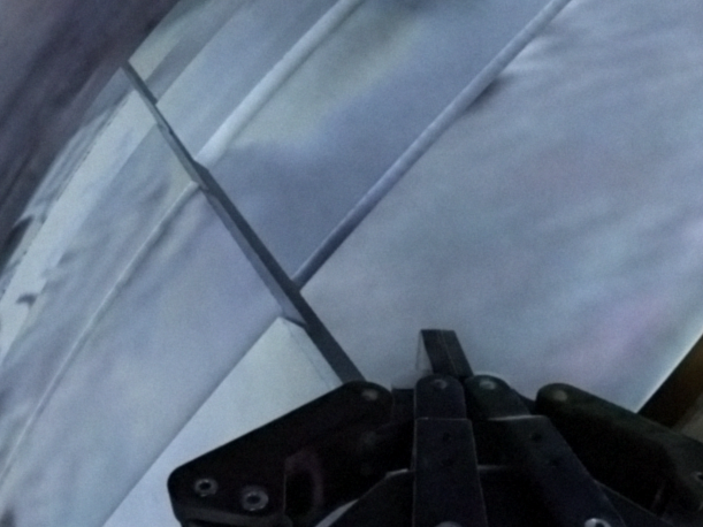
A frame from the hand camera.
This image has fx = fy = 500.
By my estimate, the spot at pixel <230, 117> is thirty-one centimetres from the camera.
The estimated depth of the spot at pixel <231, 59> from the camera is thirty-five centimetres.
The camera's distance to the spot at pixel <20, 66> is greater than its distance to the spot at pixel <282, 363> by forty centimetres.
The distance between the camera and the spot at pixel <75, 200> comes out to forty-seven centimetres.
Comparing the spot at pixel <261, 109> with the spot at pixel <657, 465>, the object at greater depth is the spot at pixel <261, 109>.
